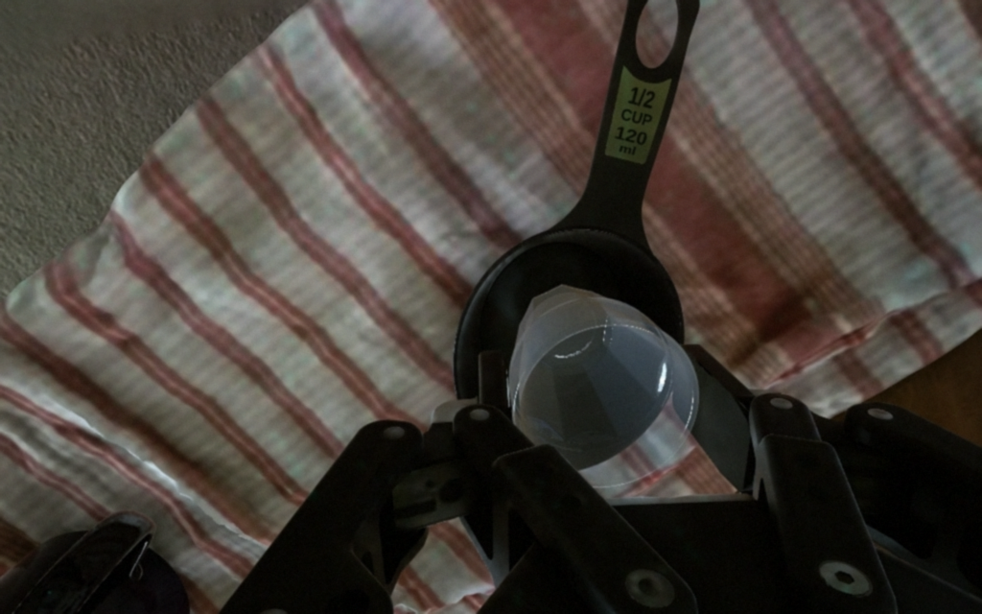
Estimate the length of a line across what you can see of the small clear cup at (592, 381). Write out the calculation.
Physical span ≈ 5.6 cm
Edge pixels: (518, 328), (681, 445)
Apparent span = √((681 − 518)² + (445 − 328)²) = 201 px
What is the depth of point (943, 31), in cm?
19.9
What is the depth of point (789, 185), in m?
0.220
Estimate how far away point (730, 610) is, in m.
0.074
